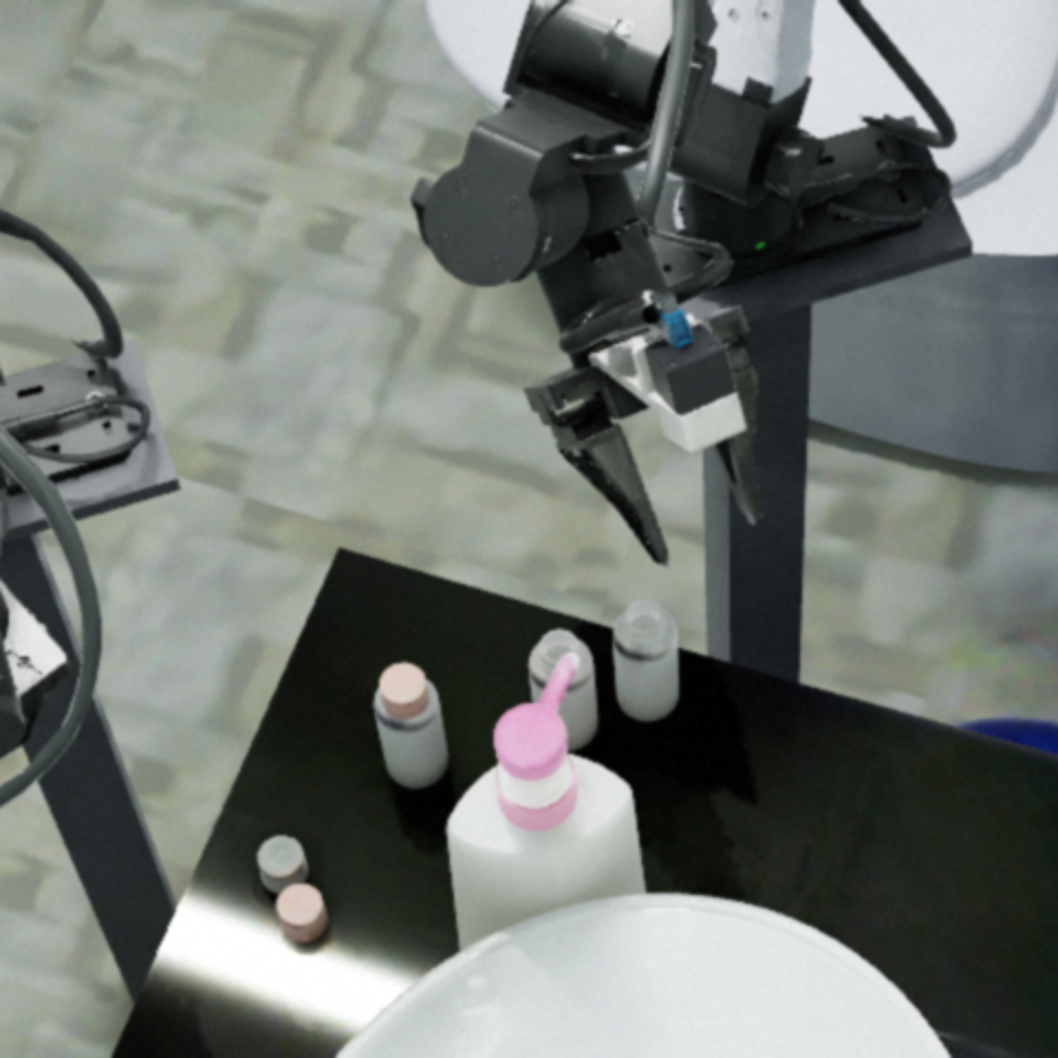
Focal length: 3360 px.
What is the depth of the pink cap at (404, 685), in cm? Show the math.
Real size ~ 2.7 cm
Edge pixels: (404, 664), (404, 718)
Size in the image = 718 - 664 = 54 px
Depth = focal length * real size / size in the image = 3360 * 2.7 / 54 = 168.0 cm
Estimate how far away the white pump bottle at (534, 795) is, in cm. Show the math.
Real size ~ 7.8 cm
Edge pixels: (447, 822), (612, 771)
Size in the image = sqrt((612 - 447)**2 + (822 - 771)**2) = 173 px
Depth = focal length * real size / size in the image = 3360 * 7.8 / 173 = 151.5 cm
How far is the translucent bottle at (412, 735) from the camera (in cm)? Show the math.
Real size ~ 3.1 cm
Edge pixels: (381, 742), (442, 730)
Size in the image = sqrt((442 - 381)**2 + (742 - 730)**2) = 62 px
Depth = focal length * real size / size in the image = 3360 * 3.1 / 62 = 168.0 cm
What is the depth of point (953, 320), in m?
2.491
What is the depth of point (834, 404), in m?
2.676
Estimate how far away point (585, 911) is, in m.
1.539
